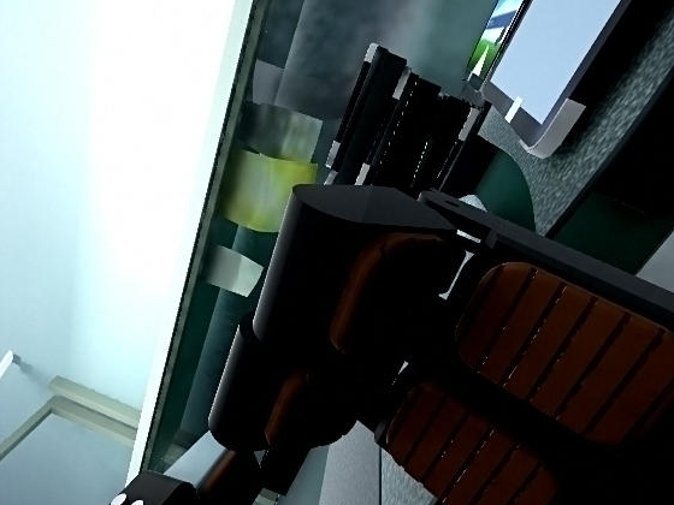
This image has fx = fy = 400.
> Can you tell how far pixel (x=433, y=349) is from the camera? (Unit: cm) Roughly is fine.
7 centimetres
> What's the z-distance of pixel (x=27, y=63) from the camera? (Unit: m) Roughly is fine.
0.89 metres
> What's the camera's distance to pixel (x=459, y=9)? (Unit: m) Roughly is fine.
0.71 metres
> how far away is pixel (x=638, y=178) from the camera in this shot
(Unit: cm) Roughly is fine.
19 centimetres
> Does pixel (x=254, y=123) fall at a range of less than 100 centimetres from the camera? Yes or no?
yes
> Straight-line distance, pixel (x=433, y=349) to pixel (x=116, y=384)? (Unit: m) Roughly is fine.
1.44 metres
